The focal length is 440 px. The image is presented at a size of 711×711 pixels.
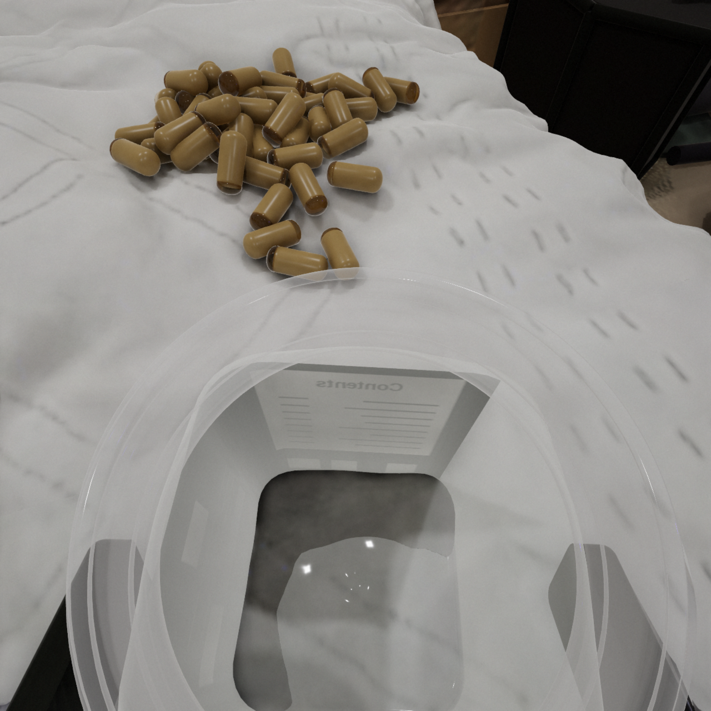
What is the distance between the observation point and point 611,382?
155mm

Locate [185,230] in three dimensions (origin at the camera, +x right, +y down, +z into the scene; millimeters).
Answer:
(-74, -54, 190)

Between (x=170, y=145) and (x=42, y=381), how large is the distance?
0.387ft

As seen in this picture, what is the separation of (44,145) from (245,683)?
23.6 centimetres

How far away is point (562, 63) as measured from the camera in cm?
113.3

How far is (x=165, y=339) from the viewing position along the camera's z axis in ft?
0.564

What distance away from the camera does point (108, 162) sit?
0.206m

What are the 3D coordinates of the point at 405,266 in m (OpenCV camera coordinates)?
(0.022, -0.039, 0.190)

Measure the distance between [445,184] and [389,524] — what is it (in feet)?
0.521

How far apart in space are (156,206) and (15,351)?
8.4cm

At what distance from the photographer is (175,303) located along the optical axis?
0.583 ft

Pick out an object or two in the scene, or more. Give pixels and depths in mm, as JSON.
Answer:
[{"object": "jar", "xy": [519, 471], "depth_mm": 93}, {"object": "capsule", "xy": [234, 78], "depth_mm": 213}]

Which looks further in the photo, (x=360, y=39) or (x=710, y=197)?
(x=710, y=197)

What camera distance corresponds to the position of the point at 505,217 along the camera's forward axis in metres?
0.192

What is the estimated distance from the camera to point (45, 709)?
63 millimetres

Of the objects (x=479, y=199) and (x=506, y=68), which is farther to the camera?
(x=506, y=68)

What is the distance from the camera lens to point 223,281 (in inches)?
7.31

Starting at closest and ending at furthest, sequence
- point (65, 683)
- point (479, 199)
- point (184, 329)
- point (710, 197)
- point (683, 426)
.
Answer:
point (65, 683) < point (683, 426) < point (184, 329) < point (479, 199) < point (710, 197)
